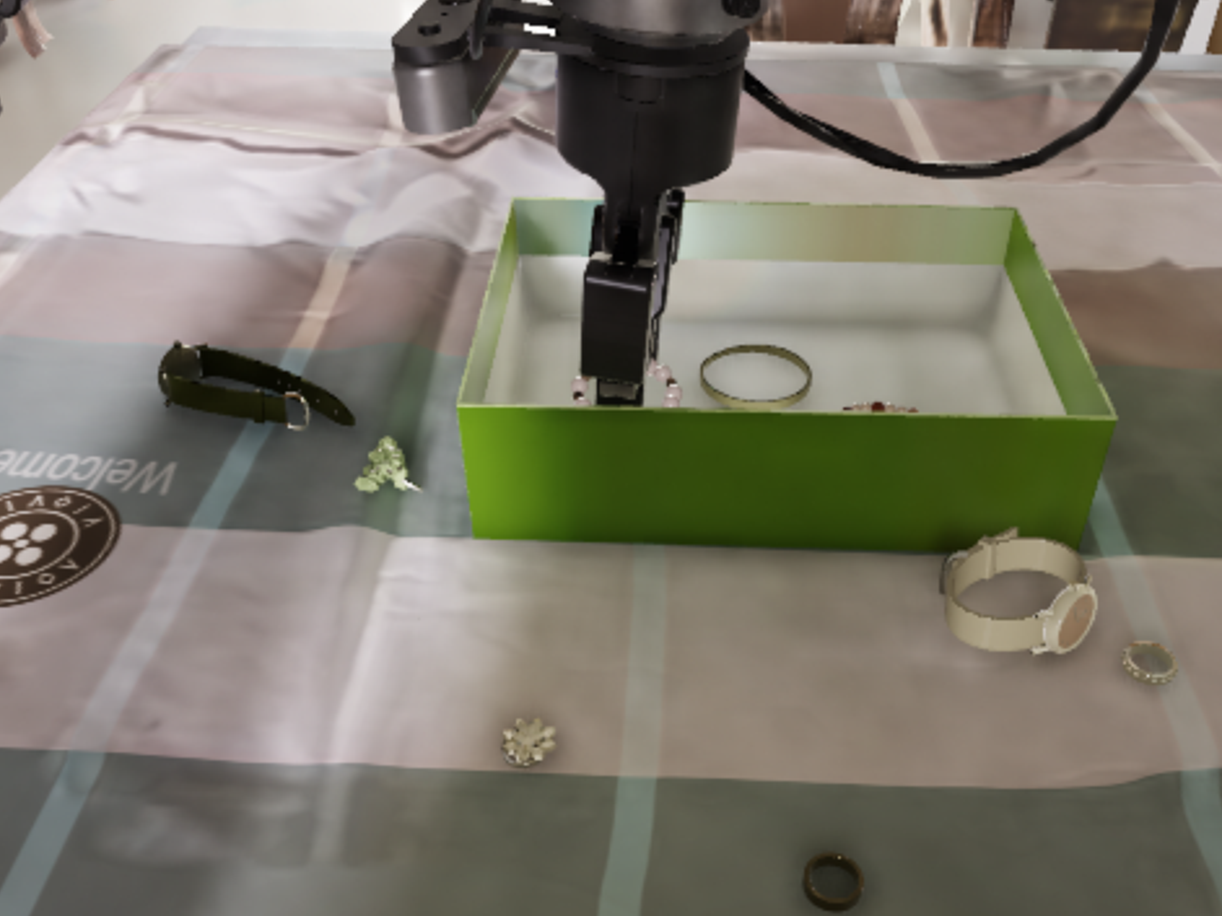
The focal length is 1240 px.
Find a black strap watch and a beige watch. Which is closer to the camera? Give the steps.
Black strap watch: at (185, 359), depth ≈ 64.0 cm
Beige watch: at (1054, 624), depth ≈ 49.7 cm
Comparison: 49.7 < 64.0
Closer to the camera: beige watch
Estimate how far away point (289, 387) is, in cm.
64.7
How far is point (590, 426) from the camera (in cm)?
52.4
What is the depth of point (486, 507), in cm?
55.4
